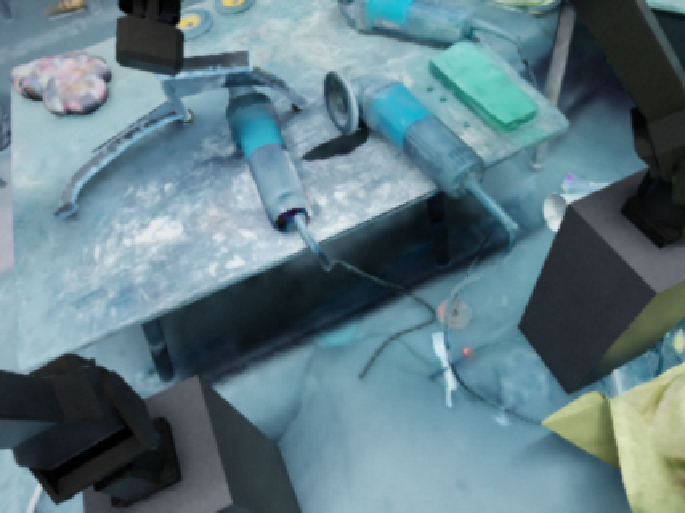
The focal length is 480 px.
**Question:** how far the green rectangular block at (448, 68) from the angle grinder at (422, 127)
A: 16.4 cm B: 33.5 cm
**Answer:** A

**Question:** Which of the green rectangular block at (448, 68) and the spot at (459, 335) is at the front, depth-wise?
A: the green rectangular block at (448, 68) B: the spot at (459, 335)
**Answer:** A

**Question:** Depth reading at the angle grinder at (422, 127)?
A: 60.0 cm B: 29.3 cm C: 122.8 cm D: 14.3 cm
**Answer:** A

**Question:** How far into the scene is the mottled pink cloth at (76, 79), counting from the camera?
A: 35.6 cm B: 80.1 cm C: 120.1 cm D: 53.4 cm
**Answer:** B

